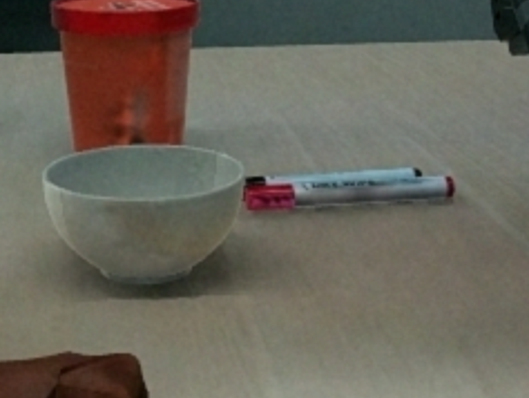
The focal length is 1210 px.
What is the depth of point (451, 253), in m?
0.743
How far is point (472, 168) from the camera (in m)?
0.926
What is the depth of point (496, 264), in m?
0.723
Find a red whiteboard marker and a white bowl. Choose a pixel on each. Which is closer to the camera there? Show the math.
Red whiteboard marker: pixel (347, 195), depth ≈ 82.9 cm
White bowl: pixel (181, 211), depth ≈ 65.6 cm
Compare the depths: 65.6 < 82.9
Answer: white bowl
